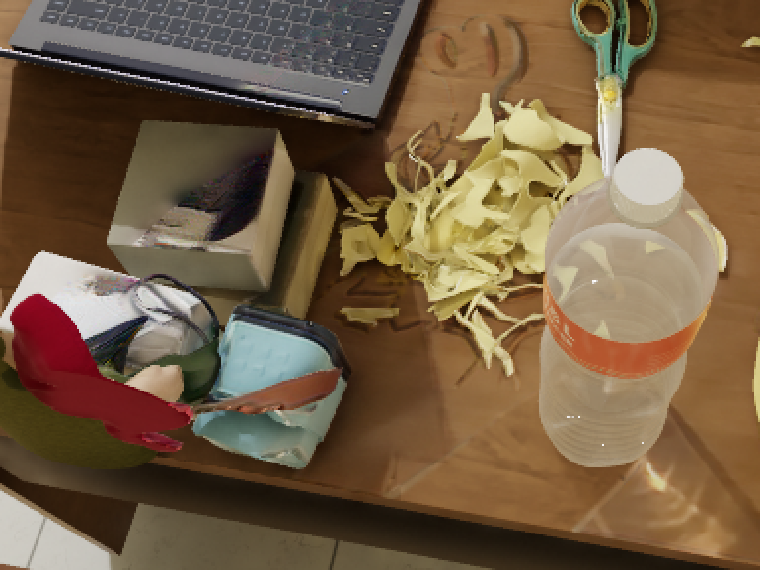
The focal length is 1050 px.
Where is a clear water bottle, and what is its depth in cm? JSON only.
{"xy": [610, 271], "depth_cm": 47.3}
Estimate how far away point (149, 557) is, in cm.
139.8
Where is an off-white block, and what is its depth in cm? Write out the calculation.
Location: (226, 180)
Endpoints: (120, 192), (286, 214)
Apparent size = sqrt((286 - 120)^2 + (214 - 192)^2) = 167 px
Real size: about 11.4 cm
Distance from the camera = focal length * real size / apparent size = 1050 * 11.4 / 167 = 71.7 cm
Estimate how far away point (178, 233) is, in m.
0.704
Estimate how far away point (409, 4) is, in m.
0.902
